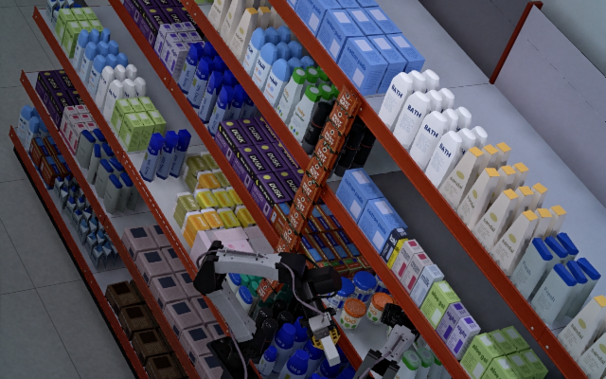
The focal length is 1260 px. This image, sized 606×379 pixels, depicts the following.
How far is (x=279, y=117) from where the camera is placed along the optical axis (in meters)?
3.81

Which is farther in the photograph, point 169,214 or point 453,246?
point 169,214

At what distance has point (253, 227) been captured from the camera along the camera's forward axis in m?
4.15

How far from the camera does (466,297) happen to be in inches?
136.88

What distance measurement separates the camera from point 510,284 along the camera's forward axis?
3040 millimetres

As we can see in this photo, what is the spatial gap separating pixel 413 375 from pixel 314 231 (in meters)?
0.61

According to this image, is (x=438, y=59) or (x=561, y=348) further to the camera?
(x=438, y=59)

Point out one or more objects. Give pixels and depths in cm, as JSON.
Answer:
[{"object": "small powder bottle", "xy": [272, 352], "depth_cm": 384.5}]

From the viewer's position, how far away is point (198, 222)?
4.20m

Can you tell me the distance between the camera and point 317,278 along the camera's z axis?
3404mm

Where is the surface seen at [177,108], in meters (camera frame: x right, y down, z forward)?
(-0.477, -0.308, 4.780)

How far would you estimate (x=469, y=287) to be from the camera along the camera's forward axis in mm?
3510

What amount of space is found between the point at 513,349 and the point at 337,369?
0.76 m

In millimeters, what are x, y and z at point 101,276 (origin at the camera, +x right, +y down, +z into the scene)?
(-780, 336, 4881)

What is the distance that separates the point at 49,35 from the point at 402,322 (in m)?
2.15

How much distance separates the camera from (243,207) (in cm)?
432.6

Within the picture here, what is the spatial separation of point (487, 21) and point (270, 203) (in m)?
0.86

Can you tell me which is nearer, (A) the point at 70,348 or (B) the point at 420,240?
(B) the point at 420,240
